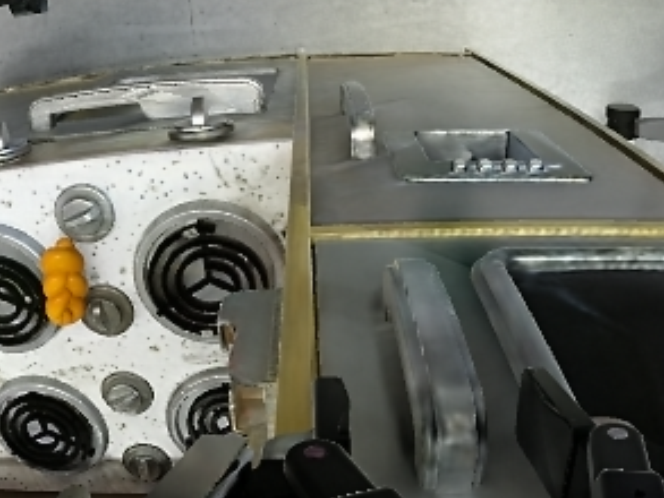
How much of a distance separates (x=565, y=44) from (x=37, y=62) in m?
0.896

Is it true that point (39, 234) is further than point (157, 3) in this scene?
No

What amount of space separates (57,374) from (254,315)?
0.387m

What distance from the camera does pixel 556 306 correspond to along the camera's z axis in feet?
0.826

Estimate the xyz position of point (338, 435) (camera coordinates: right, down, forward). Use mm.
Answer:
(2, 39, 127)

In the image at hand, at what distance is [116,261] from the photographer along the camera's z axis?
0.525 meters

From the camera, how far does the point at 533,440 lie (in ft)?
0.493

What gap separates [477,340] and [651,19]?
1.011m

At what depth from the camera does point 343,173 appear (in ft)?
1.409

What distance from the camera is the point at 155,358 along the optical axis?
1.869 ft

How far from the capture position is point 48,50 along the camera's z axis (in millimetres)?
972

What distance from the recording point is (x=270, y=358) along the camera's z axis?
0.818ft

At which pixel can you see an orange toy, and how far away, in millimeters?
[69, 279], 504 millimeters

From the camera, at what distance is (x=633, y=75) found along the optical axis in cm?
102.4

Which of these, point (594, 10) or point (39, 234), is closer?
point (39, 234)

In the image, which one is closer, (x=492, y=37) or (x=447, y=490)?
(x=447, y=490)

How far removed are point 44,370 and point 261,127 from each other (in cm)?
31.6

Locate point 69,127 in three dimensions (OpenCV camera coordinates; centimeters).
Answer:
(-26.5, -13.0, 60.0)
